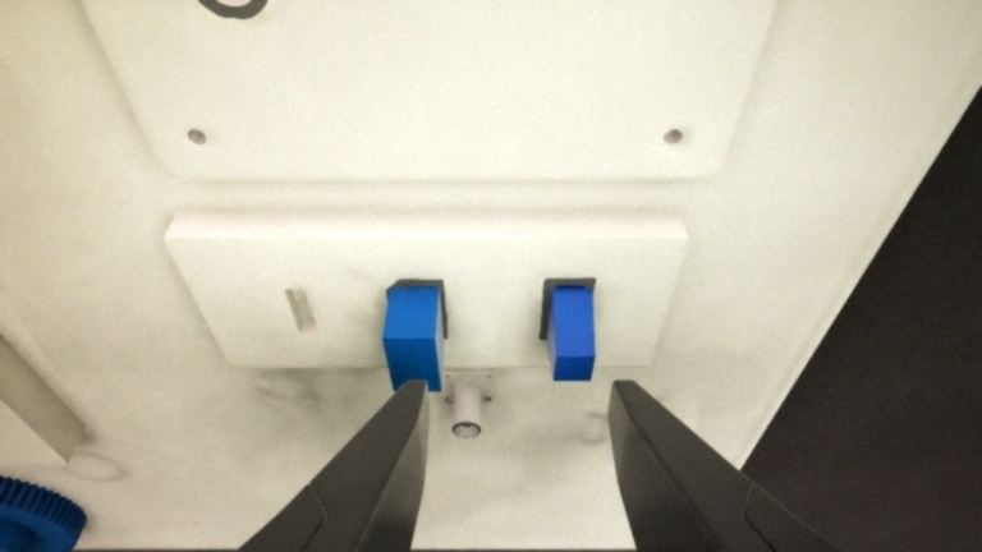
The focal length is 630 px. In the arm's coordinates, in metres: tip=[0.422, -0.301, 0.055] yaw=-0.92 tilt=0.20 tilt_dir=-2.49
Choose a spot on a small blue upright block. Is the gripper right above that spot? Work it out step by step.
Small blue upright block: at (567, 330)
Spot straight below the gripper: (515, 271)
Error right in the image ≈ 0.012 m
Error up in the image ≈ -0.008 m
Image right, in the arm's axes = (cos(yaw), sin(yaw)) = (cos(-0.92), sin(-0.92)) = (0.606, -0.796)
Image up, in the arm's axes = (-sin(yaw), cos(yaw)) = (0.796, 0.606)
Move = error right × image right + error up × image up = 0.012 × (0.606, -0.796) + (-0.008) × (0.796, 0.606) = (0.001, -0.014) m
Target = tip + move = (0.422, -0.301) + (0.001, -0.014) = (0.423, -0.315) m
Distance to move = √(0.001² + (-0.014)²) = 0.014 m
Lined up (within 0.02 m)? 0.014 < 0.02, so yes
